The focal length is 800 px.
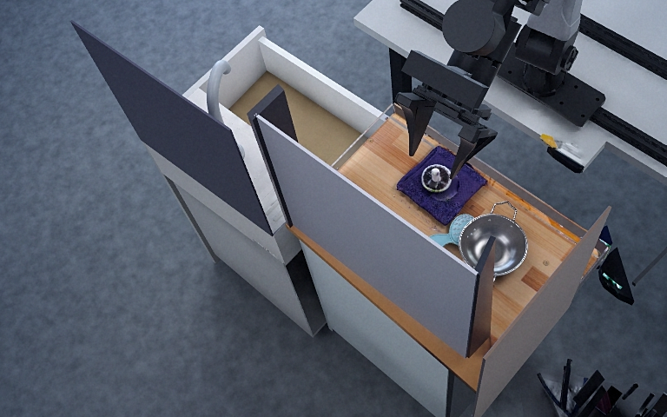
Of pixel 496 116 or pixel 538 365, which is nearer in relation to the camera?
pixel 538 365

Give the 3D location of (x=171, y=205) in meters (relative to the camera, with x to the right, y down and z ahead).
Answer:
(-0.385, -0.007, 1.902)

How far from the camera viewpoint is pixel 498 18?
2.771ft

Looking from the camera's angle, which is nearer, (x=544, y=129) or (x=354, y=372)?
(x=544, y=129)

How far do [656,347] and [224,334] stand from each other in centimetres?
89.8

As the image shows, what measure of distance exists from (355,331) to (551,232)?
477mm

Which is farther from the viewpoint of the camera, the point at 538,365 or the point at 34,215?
the point at 34,215

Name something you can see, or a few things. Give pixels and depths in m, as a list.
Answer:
- round knobbed disc (440,179): 1.225 m

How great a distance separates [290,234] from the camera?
1.28 m

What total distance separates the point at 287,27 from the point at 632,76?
104.3cm

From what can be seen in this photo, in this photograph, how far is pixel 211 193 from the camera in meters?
1.31

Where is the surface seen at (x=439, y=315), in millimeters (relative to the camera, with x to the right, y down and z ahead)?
(139, 141, 1055)

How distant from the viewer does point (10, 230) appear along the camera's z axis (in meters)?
1.92

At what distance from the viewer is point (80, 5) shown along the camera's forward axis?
7.331ft

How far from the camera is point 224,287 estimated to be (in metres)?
1.79

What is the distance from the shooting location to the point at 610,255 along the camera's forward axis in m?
1.22

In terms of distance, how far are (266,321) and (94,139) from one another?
677 millimetres

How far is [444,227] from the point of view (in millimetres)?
1215
